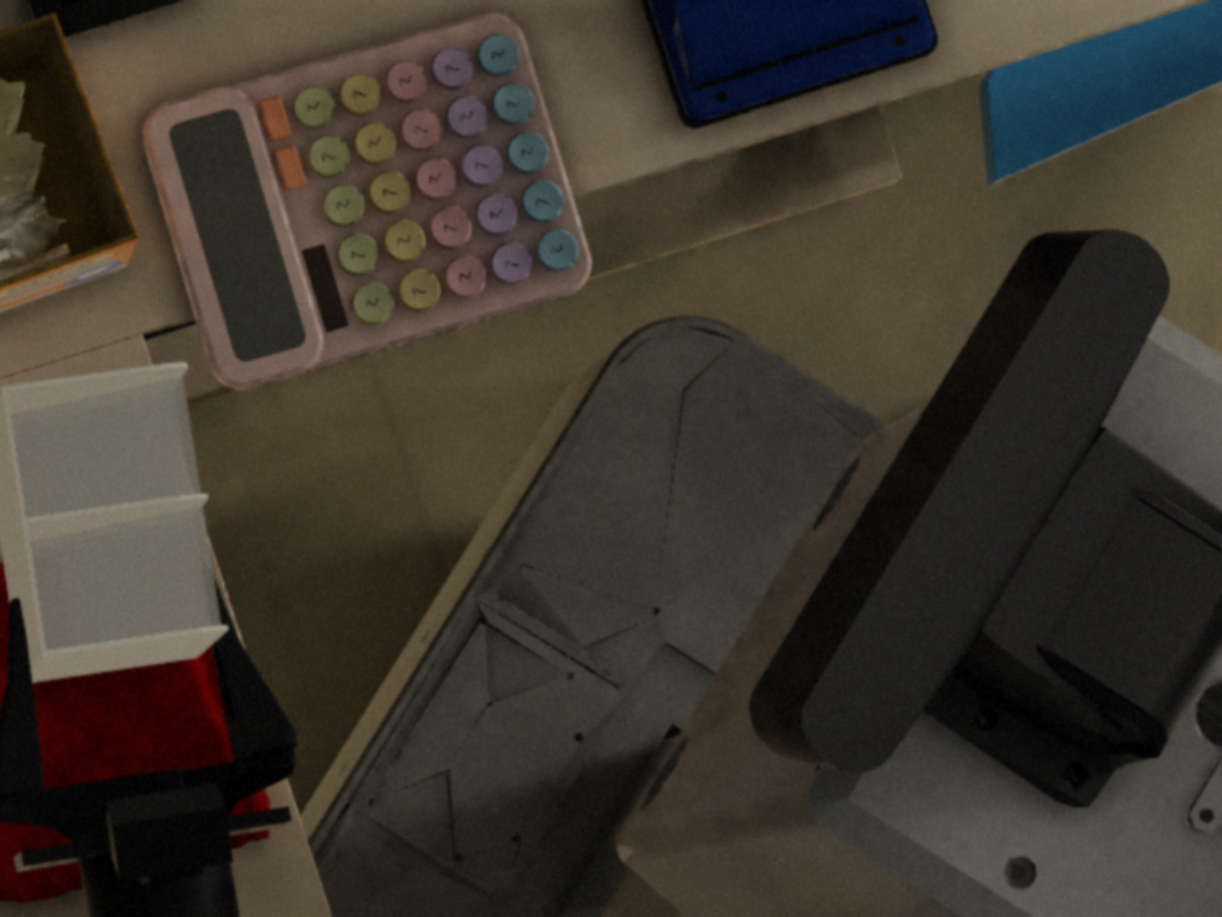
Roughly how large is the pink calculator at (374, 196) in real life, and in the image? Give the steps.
Physical size ≈ 16.6 cm
Opposite edges: (176, 254), (556, 144)
Apparent size = √((556 - 176)² + (254 - 144)²) = 396 px
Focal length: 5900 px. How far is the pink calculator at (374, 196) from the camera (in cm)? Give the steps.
Depth = focal length · physical size / apparent size = 5900 · 16.6 / 396 = 247.3 cm
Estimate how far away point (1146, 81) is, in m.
3.058
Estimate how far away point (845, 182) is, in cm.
324.3
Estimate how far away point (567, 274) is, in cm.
247.5
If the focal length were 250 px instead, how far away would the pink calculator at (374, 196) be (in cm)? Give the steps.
Depth = focal length · physical size / apparent size = 250 · 16.6 / 396 = 10.5 cm
